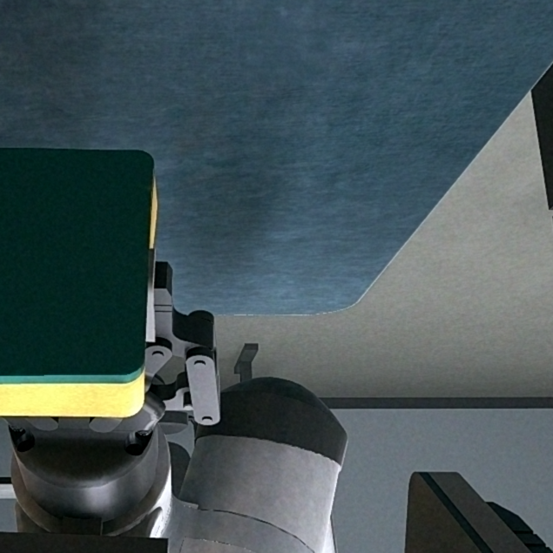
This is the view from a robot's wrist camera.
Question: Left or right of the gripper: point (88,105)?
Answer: That's left.

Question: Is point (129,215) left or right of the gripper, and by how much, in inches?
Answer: 0.4in left, approximately.

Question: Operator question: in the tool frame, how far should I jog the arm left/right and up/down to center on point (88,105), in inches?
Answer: It's 1.6in left and 3.3in up.

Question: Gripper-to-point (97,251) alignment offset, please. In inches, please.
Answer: You'd go 0.8in left and 0.8in up.

